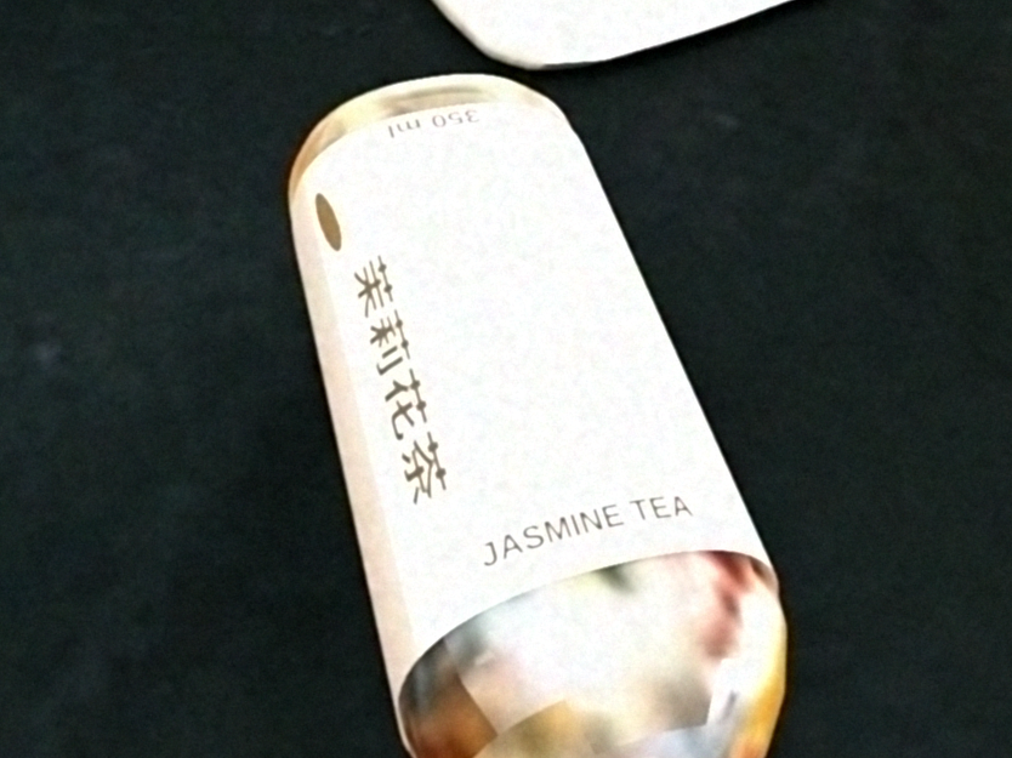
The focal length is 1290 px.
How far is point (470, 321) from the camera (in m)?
0.225
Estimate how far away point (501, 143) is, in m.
0.256
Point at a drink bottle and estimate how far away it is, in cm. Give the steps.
Location: (479, 484)
Opposite edges: (360, 545), (701, 409)
Size in the image = √((701 − 360)² + (545 − 409)²) = 367 px
Actual size ≈ 6.2 cm
Depth = focal length × actual size / size in the image = 1290 × 6.2 / 367 = 21.8 cm
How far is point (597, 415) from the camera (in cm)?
21.4
